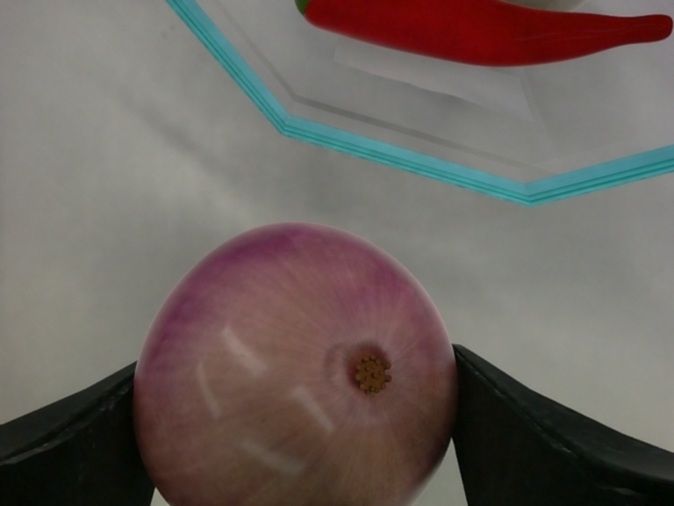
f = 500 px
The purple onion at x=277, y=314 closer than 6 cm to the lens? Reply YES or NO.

NO

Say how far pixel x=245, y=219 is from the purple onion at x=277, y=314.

18.1 cm

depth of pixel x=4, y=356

26.0 cm

